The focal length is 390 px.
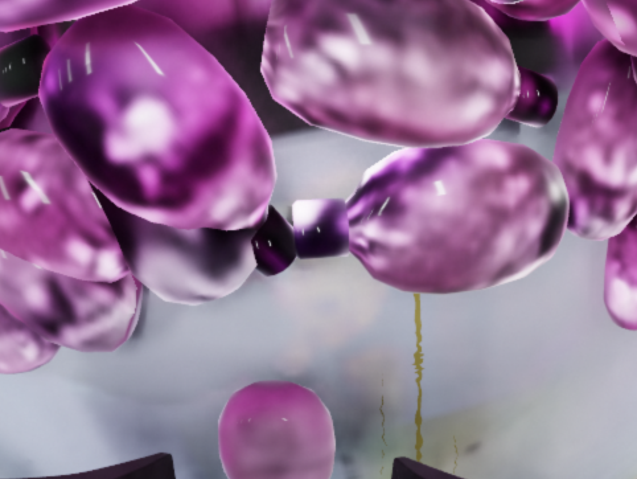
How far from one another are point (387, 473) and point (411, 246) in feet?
0.388

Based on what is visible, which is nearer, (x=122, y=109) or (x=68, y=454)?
(x=122, y=109)

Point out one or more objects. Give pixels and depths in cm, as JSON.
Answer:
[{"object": "pink bottle", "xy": [270, 417], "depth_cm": 10.5}]

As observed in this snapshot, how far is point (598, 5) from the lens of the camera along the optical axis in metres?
0.043

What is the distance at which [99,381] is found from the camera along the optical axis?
0.399 feet

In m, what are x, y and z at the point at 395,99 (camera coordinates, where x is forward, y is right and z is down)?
(0.074, 0.016, -0.028)

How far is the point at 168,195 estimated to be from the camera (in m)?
0.075

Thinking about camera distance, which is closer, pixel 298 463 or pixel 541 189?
pixel 541 189

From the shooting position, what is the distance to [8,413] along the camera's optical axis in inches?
5.10

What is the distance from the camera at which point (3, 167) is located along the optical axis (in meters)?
0.073

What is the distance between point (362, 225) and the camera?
87mm

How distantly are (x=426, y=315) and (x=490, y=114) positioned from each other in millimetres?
65

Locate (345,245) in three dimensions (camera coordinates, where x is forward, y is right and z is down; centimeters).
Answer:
(8.8, 0.6, 0.1)

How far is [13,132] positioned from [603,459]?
327 mm

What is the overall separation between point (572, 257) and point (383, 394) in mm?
82

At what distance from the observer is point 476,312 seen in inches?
4.69

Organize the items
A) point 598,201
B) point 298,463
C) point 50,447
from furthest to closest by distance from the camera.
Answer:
point 50,447 > point 298,463 > point 598,201

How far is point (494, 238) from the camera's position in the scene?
86 millimetres
